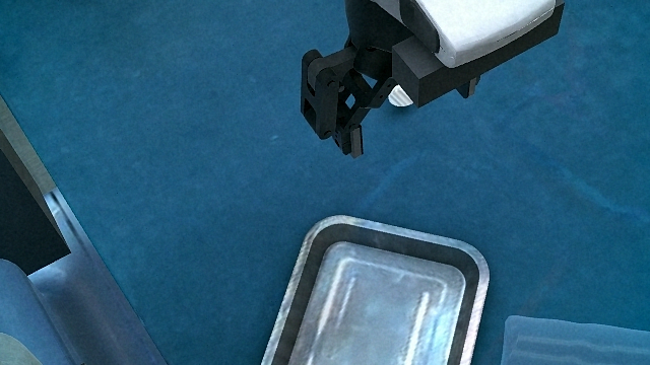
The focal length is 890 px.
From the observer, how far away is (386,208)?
0.93 metres

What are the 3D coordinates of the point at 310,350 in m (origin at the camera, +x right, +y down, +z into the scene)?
(-0.014, 0.162, 0.856)

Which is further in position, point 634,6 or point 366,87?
point 634,6

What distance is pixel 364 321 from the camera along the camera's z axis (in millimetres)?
868

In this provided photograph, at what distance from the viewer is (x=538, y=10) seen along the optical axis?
434mm

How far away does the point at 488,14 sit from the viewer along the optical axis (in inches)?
16.82

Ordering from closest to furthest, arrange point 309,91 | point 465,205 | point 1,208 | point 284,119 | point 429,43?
1. point 429,43
2. point 309,91
3. point 465,205
4. point 284,119
5. point 1,208

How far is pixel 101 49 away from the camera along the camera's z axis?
107.8cm

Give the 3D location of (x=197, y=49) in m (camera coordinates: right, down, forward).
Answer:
(-0.153, -0.160, 1.067)

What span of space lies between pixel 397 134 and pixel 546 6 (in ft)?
1.80

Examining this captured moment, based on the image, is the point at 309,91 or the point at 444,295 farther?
the point at 444,295

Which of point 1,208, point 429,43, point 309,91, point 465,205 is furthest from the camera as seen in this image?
point 1,208

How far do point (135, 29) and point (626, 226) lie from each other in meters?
0.61

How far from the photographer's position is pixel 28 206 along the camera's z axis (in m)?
1.19

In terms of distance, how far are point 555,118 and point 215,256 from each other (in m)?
0.40

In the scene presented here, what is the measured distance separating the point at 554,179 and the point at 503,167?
0.05m

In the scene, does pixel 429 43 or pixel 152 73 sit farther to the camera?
pixel 152 73

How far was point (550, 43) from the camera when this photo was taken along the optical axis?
103.6 centimetres

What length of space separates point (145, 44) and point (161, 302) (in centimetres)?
34.6

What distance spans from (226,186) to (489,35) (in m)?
0.57

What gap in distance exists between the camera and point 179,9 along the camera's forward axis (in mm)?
1103

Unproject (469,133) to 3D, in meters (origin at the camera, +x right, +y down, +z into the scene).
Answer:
(0.159, -0.054, 0.977)

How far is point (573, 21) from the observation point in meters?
1.05
